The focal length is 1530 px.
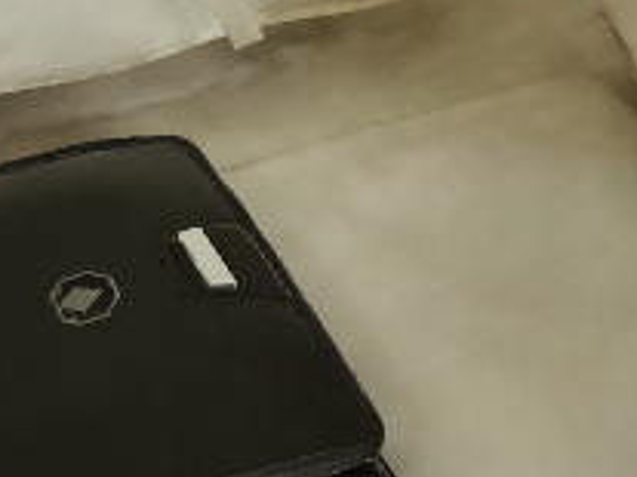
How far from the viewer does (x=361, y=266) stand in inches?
11.39

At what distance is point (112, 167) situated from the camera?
0.872 ft

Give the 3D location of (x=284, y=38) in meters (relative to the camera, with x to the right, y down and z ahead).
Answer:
(-0.008, -0.047, 0.355)

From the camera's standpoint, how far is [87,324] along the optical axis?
0.766 ft

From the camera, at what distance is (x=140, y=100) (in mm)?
332

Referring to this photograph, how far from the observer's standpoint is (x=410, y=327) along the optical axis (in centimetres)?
27.8

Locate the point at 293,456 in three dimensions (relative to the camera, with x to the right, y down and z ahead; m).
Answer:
(-0.004, 0.032, 0.225)

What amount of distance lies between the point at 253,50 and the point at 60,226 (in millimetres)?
112

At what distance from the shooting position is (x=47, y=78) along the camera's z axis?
0.295 m

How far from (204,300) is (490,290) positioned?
0.070 meters

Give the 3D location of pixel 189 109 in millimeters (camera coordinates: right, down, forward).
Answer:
(-28, -28, 331)

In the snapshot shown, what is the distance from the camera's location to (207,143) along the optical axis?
321mm

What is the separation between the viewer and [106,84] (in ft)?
1.099

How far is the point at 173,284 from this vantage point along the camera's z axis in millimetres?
242
